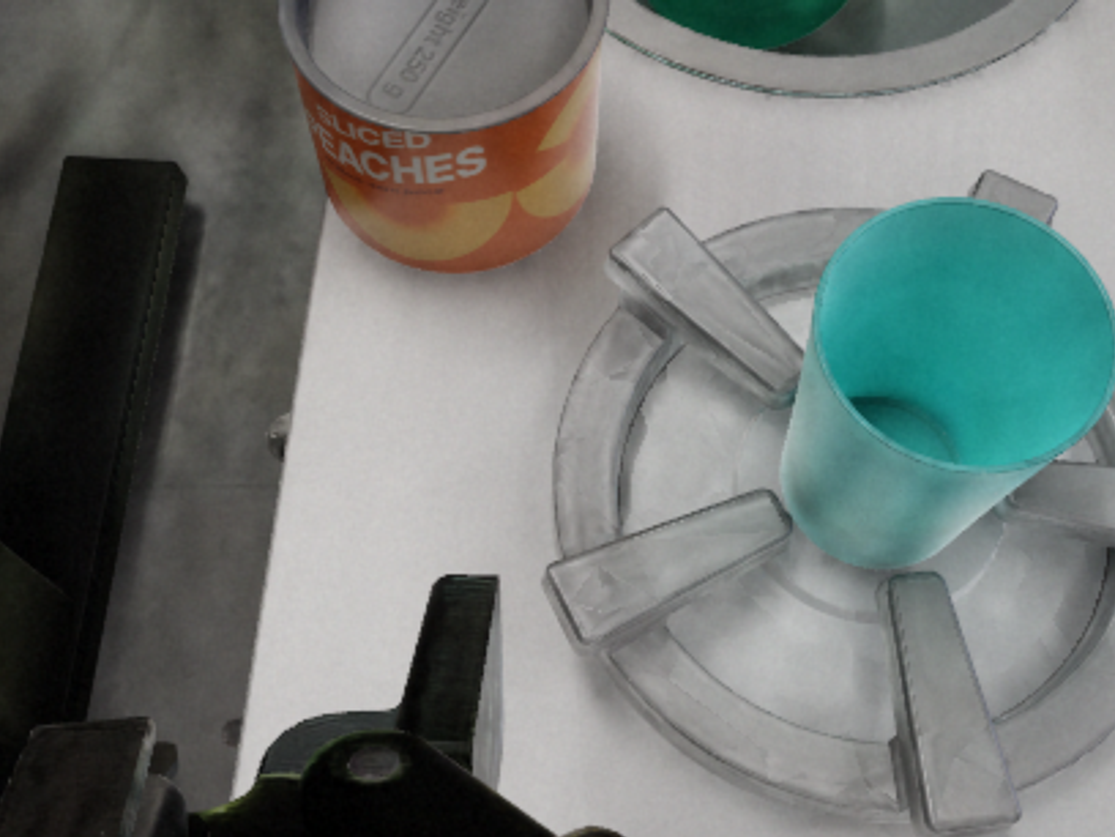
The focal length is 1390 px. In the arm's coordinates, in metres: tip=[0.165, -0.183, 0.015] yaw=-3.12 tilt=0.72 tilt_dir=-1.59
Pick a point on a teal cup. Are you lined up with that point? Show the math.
Teal cup: pixel (944, 299)
Where the gripper would land if lowered vertically: (741, 753)
Offset right in the picture ≈ 0.034 m
Offset up in the picture ≈ 0.075 m
Picture right, in the arm's axes = (cos(yaw), sin(yaw)) = (cos(-3.12), sin(-3.12)) = (-1.000, -0.022)
Picture up, in the arm's axes = (-sin(yaw), cos(yaw)) = (0.022, -1.000)
Move = offset right × picture right + offset up × picture up = 0.034 × (-1.000, -0.022) + 0.075 × (0.022, -1.000) = (-0.032, -0.076) m
Target = tip + move = (0.165, -0.183) + (-0.032, -0.076) = (0.133, -0.259) m
Length of the move = √((-0.032)² + (-0.076)²) = 0.082 m
Lined up (within 0.02 m)? 0.082 ≥ 0.02, so no
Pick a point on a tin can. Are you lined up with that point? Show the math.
Tin can: pixel (468, 195)
Where the gripper would land if lowered vertically: (741, 753)
Offset right in the picture ≈ -0.056 m
Offset up in the picture ≈ 0.107 m
Picture right, in the arm's axes = (cos(yaw), sin(yaw)) = (cos(-3.12), sin(-3.12)) = (-1.000, -0.022)
Picture up, in the arm's axes = (-sin(yaw), cos(yaw)) = (0.022, -1.000)
Move = offset right × picture right + offset up × picture up = -0.056 × (-1.000, -0.022) + 0.107 × (0.022, -1.000) = (0.058, -0.106) m
Target = tip + move = (0.165, -0.183) + (0.058, -0.106) = (0.223, -0.289) m
Length of the move = √(0.058² + (-0.106)²) = 0.121 m
Lined up (within 0.02 m)? 0.121 ≥ 0.02, so no
